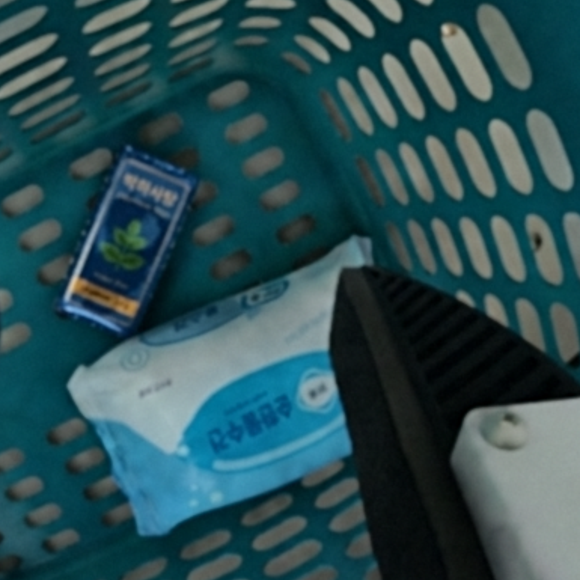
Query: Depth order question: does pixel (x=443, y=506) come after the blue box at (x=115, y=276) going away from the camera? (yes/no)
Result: No.
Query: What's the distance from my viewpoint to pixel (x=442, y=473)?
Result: 73 millimeters.
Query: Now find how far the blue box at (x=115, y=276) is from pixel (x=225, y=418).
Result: 76 millimeters.
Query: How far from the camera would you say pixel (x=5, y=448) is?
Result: 254 millimeters.
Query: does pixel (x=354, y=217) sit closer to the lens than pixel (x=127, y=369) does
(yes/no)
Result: No.
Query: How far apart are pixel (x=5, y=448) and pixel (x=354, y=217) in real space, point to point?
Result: 211 millimeters.
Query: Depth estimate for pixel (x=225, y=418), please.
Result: 230 millimeters.
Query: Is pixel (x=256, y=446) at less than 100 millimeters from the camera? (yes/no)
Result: No.
